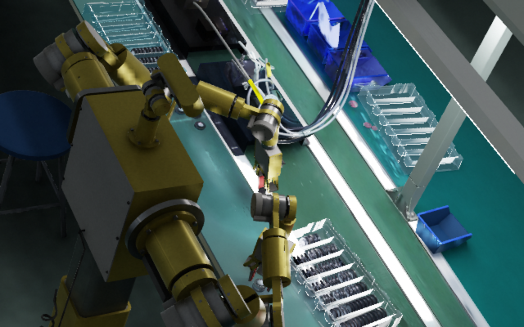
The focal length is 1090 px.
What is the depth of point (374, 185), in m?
3.382
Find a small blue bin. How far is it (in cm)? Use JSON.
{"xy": [435, 233], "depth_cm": 329.9}
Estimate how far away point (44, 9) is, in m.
4.762
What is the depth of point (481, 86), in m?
2.353
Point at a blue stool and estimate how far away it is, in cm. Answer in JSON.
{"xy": [29, 114], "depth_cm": 359.3}
